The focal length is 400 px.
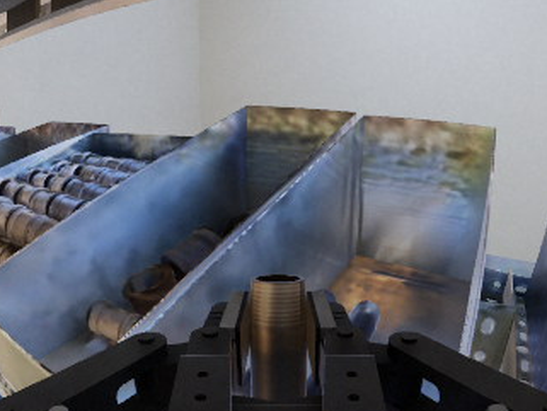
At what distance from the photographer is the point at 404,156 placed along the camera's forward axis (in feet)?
1.142

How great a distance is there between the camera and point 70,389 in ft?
0.253

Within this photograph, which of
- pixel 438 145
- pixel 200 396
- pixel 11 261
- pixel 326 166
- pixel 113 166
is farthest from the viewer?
pixel 113 166

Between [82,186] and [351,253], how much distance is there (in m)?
0.283

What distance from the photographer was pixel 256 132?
42.1 cm

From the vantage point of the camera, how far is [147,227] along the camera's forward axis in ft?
1.056

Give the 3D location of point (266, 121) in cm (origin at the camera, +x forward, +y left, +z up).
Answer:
(41.1, 0.8, 8.8)

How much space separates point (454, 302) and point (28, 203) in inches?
16.57

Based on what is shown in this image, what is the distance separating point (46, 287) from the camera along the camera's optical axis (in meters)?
0.241

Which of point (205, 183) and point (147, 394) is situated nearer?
point (147, 394)

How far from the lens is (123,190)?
0.957 feet

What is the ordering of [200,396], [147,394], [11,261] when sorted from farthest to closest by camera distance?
[11,261] > [147,394] > [200,396]

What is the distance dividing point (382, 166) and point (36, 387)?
0.338 meters

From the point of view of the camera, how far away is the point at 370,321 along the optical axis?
0.261 meters

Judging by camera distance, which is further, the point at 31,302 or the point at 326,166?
the point at 326,166

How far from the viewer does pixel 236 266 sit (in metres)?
0.210

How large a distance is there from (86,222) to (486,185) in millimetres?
329

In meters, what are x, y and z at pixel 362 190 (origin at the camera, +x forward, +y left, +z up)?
(0.381, -0.087, 0.015)

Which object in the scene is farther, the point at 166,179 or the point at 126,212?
the point at 166,179

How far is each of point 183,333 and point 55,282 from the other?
13.1cm

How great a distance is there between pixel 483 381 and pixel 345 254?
0.964 ft

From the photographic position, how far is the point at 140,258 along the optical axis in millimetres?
320

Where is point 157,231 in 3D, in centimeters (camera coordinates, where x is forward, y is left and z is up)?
(33.4, 10.1, -2.2)
